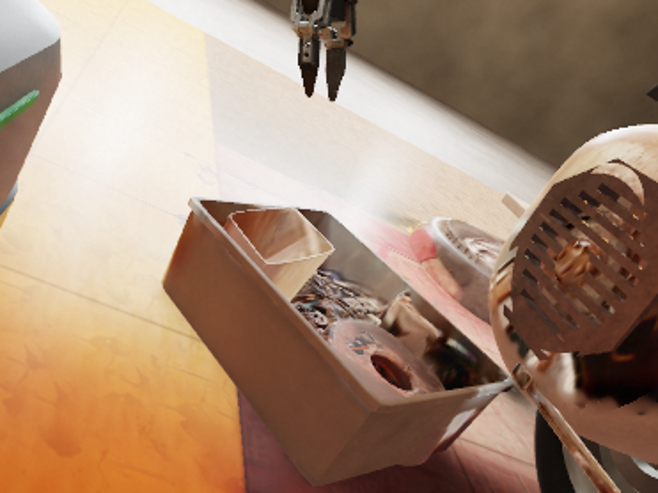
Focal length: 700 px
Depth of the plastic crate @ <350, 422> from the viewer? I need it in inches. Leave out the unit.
23.8
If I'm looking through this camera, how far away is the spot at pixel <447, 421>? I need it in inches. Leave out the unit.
29.0
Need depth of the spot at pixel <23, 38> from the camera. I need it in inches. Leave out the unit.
18.4
